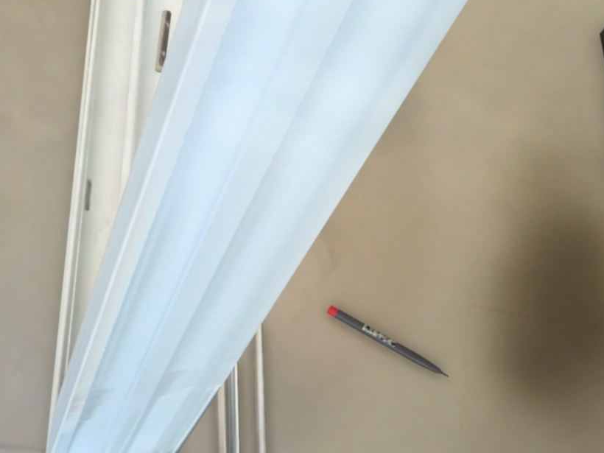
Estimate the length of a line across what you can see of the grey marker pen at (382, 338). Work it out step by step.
Physical size ≈ 12.8 cm
Endpoints: (328, 308), (448, 376)
Apparent size = √((448 − 328)² + (376 − 308)²) = 138 px
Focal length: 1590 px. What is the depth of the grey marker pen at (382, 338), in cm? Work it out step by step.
Depth = focal length × physical size ÷ apparent size = 1590 × 12.8 ÷ 138 = 147.5 cm
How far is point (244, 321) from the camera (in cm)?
96.0
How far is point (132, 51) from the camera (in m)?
1.508
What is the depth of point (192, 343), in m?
1.005
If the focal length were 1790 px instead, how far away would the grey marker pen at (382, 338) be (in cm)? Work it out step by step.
Depth = focal length × physical size ÷ apparent size = 1790 × 12.8 ÷ 138 = 166.0 cm
